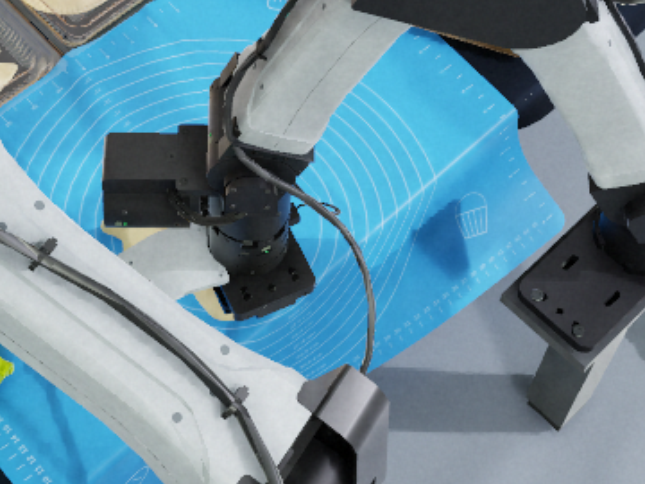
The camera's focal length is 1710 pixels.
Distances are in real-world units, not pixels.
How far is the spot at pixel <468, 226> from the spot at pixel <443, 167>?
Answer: 7 cm
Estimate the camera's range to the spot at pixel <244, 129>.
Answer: 105 cm
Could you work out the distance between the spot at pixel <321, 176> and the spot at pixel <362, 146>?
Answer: 5 cm
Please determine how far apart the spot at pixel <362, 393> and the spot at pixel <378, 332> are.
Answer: 74 cm
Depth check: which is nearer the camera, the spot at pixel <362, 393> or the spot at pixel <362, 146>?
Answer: the spot at pixel <362, 393>
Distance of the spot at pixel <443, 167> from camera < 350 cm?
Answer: yes
